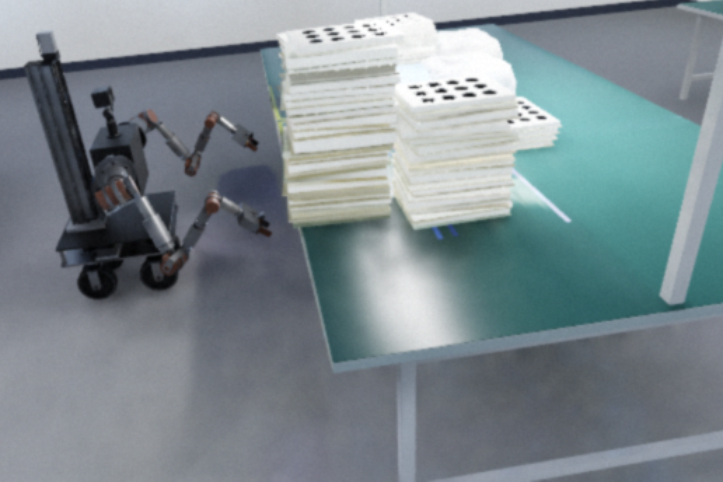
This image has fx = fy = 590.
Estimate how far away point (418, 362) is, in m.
1.485
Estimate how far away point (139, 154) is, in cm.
284.2
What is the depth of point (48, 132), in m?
2.684
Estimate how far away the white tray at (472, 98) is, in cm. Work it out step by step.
True size ≈ 33.2 cm
Opposite edges: (398, 101), (505, 87)
Size in the image = √((505 − 398)² + (101 − 87)²) = 108 px
Distance from the camera = focal length × true size ÷ size in the image = 590 × 33.2 ÷ 108 = 181.4 cm
